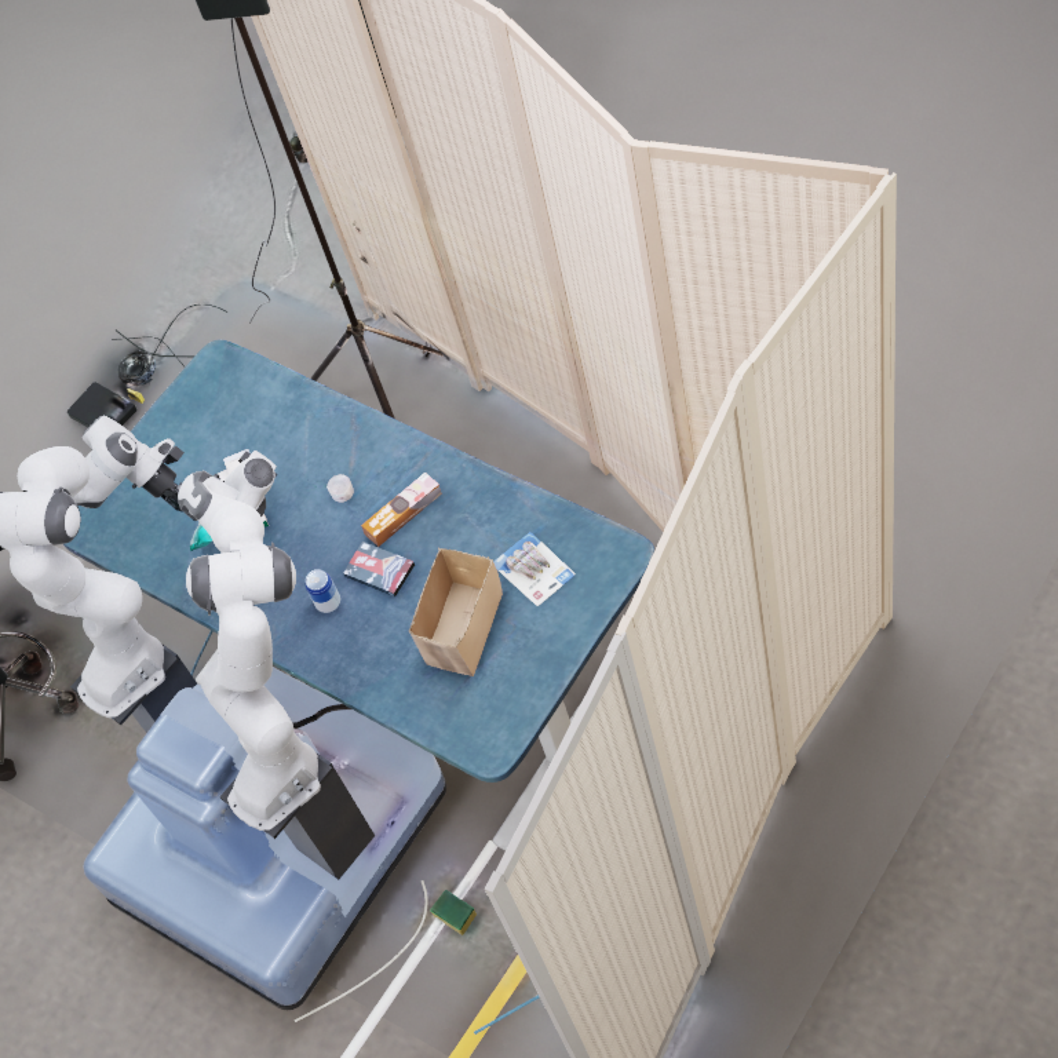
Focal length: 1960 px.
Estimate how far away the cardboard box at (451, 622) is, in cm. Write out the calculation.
Physical size ≈ 27.0 cm
Edges: (436, 666), (475, 555)
Size in the image = √((475 − 436)² + (666 − 555)²) = 118 px
Depth = focal length × physical size ÷ size in the image = 1960 × 27.0 ÷ 118 = 448.5 cm
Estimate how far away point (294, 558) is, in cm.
473.3
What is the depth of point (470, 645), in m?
4.429
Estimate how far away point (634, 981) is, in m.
4.218
